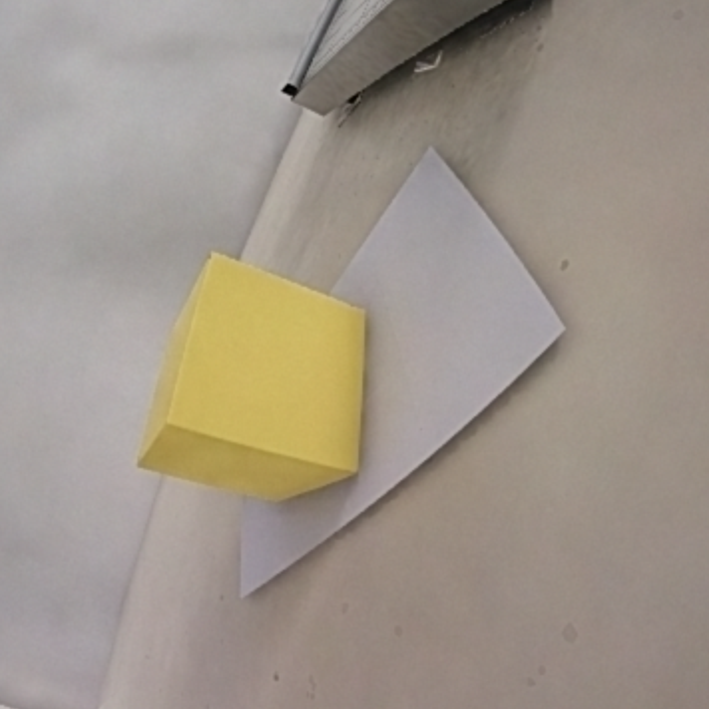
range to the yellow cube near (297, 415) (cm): 14
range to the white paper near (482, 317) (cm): 11
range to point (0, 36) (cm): 32
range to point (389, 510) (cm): 12
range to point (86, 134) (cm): 38
